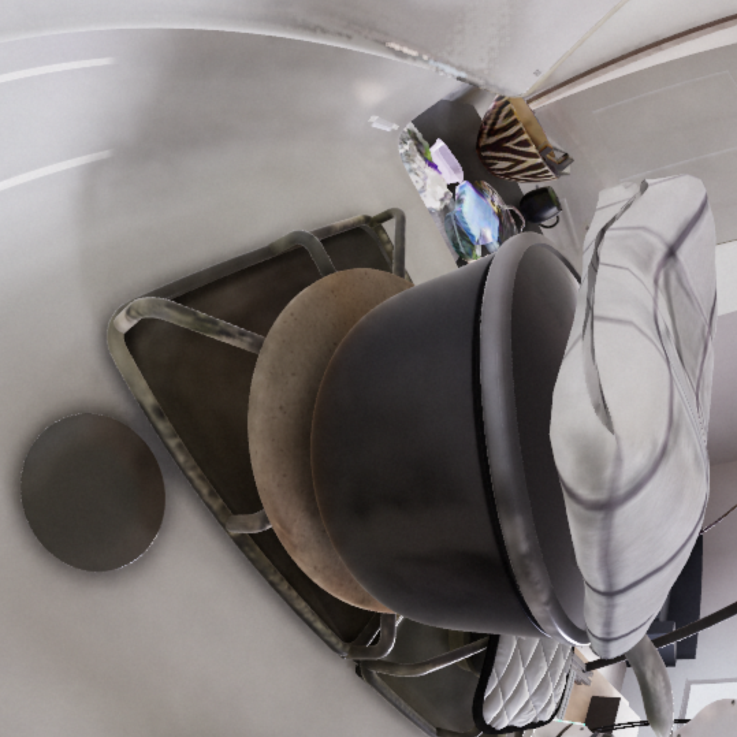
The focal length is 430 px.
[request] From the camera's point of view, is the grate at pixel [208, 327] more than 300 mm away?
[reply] no
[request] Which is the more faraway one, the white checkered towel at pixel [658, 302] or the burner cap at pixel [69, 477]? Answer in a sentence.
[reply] The burner cap lies farther out.
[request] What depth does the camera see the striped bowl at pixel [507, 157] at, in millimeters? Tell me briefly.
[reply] 903 mm.
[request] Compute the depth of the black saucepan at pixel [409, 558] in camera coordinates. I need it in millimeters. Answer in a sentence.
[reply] I'd say 122 mm.
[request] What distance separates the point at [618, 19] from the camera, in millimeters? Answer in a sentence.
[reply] The camera is 703 mm from the point at [618, 19].
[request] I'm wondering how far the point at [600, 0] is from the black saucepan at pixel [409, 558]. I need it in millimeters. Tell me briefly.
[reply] Best guess: 316 mm.
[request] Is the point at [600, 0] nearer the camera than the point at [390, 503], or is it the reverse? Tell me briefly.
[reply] The point at [390, 503].
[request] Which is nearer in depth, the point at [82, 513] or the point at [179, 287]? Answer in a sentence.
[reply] The point at [82, 513] is closest.
